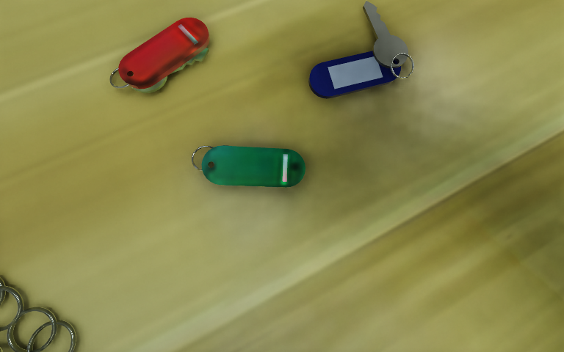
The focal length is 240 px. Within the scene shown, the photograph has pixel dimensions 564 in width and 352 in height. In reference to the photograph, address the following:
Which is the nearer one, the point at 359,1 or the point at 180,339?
the point at 180,339

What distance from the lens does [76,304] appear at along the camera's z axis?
12.5 cm

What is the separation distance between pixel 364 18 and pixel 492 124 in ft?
0.367

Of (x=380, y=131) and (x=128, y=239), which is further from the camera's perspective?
(x=380, y=131)

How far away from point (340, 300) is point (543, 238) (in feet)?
0.465

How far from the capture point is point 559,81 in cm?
16.7

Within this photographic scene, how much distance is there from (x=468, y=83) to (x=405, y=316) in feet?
0.518

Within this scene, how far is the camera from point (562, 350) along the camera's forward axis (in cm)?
14.9

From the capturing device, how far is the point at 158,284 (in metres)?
0.130

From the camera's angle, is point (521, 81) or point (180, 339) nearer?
point (180, 339)

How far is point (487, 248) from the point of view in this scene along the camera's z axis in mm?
150

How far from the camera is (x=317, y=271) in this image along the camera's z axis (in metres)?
0.139

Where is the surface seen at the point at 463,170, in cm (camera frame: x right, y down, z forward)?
(11.8, -0.4, 15.4)

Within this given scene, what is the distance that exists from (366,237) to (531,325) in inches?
4.73

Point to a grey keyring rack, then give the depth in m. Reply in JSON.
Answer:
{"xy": [15, 295], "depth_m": 0.119}

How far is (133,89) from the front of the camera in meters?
0.138

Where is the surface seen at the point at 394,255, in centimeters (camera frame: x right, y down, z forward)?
(6.9, 4.9, 14.4)

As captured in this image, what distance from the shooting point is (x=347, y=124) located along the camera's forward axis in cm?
14.9
